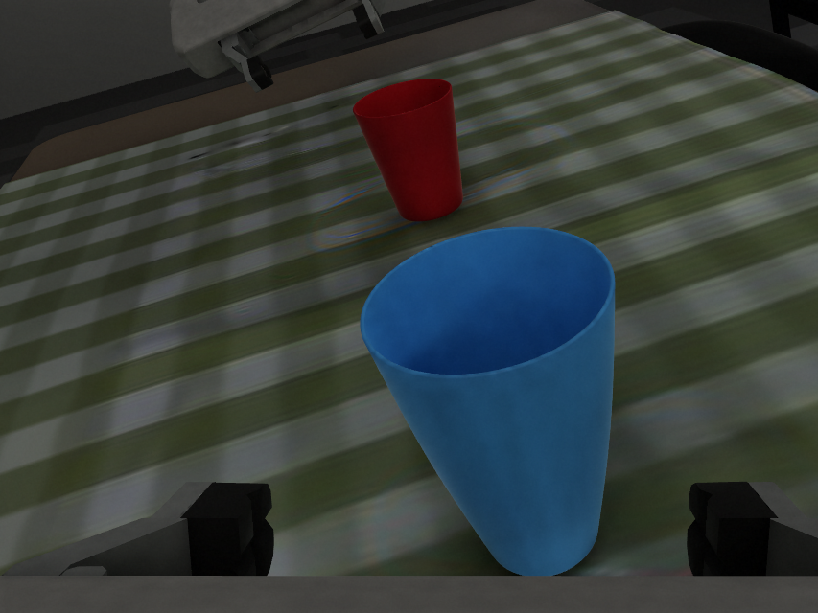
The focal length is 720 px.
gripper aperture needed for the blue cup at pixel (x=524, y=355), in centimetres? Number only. 6.3
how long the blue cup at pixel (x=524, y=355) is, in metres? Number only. 0.108
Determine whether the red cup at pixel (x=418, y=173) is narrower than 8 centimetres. Yep.
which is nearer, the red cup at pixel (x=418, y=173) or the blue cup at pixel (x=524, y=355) blue cup
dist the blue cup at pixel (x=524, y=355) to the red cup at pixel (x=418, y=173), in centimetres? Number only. 24.4
